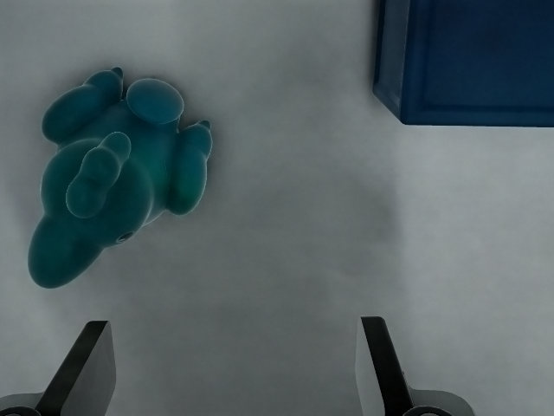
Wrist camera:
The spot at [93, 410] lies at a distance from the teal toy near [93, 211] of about 2 in.
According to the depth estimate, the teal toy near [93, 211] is 6 in from the camera.
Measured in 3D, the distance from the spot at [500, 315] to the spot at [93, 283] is 7 in.
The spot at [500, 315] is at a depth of 10 in.
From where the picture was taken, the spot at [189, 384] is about 11 in away.
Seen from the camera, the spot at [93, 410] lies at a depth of 5 in.
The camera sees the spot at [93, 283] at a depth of 10 in.
